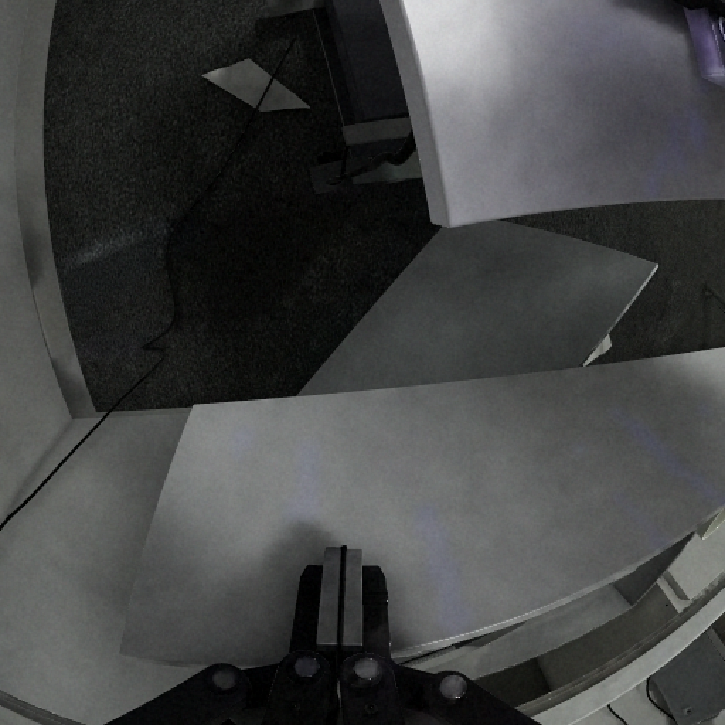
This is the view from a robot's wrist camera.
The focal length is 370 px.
finger alignment to point (419, 84) (metres; count left and down as positive): [-0.024, -0.152]
forward gap from the gripper tips along the approach axis to point (283, 534) (metres): 0.021
jaw tips to point (381, 548) forward along the approach axis (metres): 0.015
point (419, 84) forward distance from tips along the approach axis (metres): 0.035
L/R offset from the gripper to point (283, 534) (metres; count left as positive): +0.025
